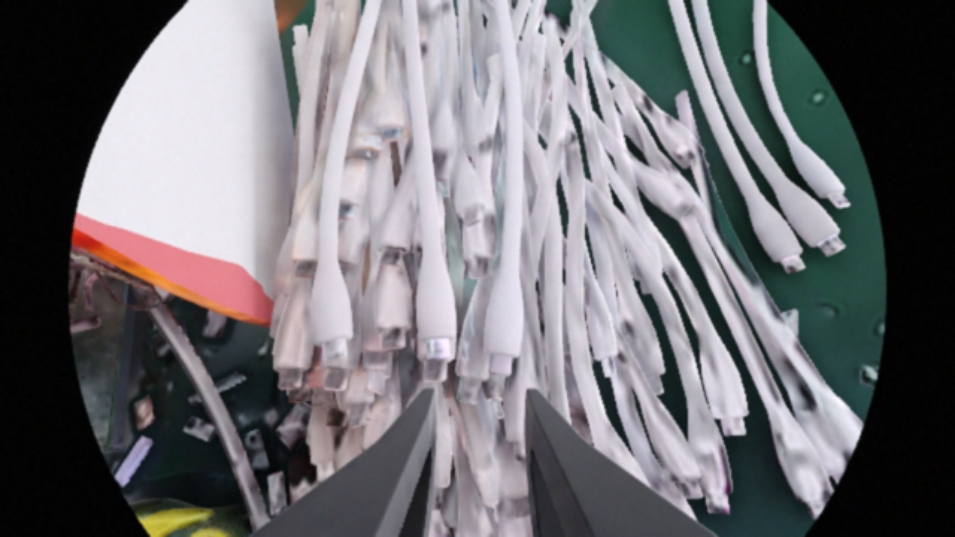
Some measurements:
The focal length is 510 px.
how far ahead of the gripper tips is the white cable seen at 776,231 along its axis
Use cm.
approximately 9.7 centimetres

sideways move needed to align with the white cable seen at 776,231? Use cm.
right 12.5 centimetres

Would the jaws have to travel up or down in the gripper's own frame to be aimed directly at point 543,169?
up

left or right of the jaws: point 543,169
right

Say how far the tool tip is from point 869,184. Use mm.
approximately 207 millimetres

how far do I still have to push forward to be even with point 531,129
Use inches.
approximately 4.7 inches

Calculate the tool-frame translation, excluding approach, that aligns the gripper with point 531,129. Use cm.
right 2.2 centimetres; up 4.9 centimetres

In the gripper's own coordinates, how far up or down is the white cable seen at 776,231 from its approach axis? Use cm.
up 1.0 centimetres

